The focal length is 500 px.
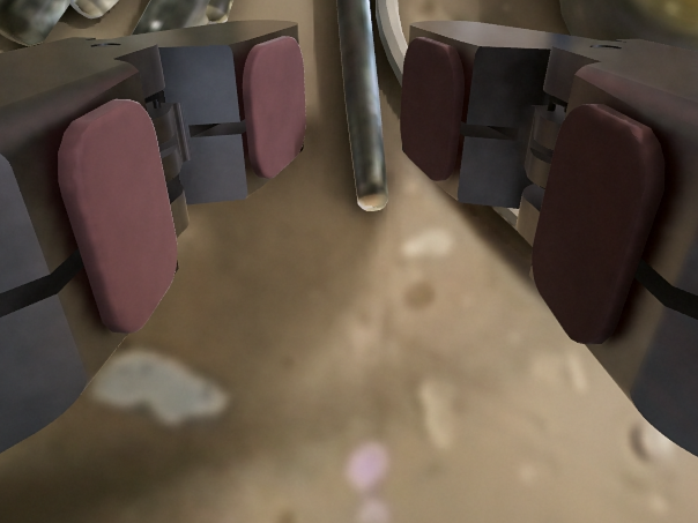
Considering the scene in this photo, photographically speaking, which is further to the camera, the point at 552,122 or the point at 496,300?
the point at 496,300

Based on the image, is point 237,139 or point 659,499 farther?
point 659,499

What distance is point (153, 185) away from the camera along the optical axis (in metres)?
0.073

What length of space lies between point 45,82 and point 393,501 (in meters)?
0.129

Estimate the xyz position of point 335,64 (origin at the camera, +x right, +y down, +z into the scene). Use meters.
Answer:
(-0.005, -0.071, 0.180)

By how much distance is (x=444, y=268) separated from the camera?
0.523 feet

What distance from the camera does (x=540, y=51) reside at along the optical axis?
3.70 inches

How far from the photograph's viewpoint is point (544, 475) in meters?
0.143

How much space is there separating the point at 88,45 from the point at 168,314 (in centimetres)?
8.7

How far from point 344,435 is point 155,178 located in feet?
0.325

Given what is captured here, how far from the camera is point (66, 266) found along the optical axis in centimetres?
6.1

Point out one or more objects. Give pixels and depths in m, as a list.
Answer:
- pen (359, 74): 0.165 m

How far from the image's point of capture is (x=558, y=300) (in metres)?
0.073

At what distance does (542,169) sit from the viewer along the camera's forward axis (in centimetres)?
9.3

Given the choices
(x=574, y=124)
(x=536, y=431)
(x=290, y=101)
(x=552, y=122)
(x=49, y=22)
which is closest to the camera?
(x=574, y=124)

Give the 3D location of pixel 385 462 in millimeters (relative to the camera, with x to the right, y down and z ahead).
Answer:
(10, 57, 143)

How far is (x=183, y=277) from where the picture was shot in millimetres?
158

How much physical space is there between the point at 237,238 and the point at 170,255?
0.082 m
